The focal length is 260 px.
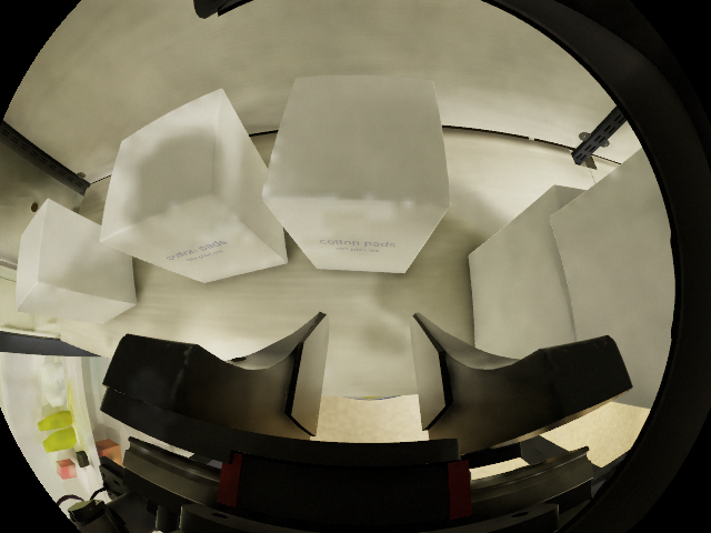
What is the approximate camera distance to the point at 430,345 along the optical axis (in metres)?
0.10

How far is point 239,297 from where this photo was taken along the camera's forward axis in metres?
0.25

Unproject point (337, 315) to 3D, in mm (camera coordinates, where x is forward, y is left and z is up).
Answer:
(240, 17, -46)

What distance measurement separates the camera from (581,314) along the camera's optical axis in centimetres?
8.6

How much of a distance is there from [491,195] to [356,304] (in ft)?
0.63

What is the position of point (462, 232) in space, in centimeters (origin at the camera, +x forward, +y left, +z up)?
(25.3, -11.0, 3.5)

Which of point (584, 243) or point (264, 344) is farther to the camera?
point (264, 344)

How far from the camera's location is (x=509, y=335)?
162 millimetres

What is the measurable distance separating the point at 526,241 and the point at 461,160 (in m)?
0.17

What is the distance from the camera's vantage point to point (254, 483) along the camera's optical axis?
0.90 inches

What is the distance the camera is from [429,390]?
0.319ft

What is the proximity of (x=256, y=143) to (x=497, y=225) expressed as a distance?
11.87 inches

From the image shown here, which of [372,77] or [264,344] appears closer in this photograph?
[372,77]

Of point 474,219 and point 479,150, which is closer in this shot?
point 474,219

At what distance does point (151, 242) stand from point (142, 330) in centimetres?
18.8

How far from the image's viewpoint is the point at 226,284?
251mm

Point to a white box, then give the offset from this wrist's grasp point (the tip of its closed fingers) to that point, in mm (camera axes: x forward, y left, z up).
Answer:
(341,195), offset (-33, 13, 55)

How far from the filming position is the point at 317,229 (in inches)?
5.75
